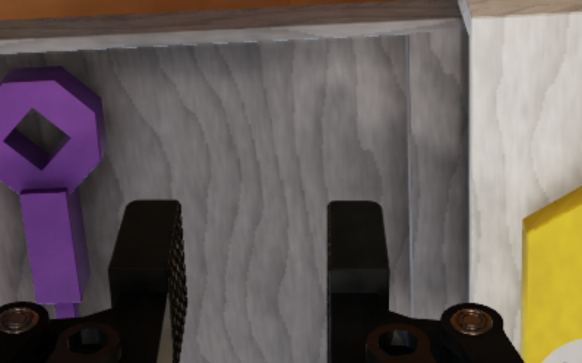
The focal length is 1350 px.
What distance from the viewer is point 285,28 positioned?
0.24 metres

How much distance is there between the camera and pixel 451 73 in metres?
0.25

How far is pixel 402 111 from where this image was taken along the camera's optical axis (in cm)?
26.0

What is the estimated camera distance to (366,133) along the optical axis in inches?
10.31

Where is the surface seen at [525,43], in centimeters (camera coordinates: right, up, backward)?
(3.9, 2.3, -22.6)

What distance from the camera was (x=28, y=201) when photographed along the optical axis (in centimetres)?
25.5

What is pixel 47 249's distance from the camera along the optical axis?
10.22 inches

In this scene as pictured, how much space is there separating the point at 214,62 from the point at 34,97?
34mm

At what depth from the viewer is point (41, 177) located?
256 mm

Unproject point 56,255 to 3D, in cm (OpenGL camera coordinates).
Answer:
(-4.5, -1.4, -26.0)

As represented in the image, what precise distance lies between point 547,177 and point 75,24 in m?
0.09

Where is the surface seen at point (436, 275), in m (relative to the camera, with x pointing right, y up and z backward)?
(0.029, -0.019, -0.264)

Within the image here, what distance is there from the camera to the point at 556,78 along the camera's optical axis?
229mm

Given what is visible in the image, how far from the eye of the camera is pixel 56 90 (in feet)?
0.81
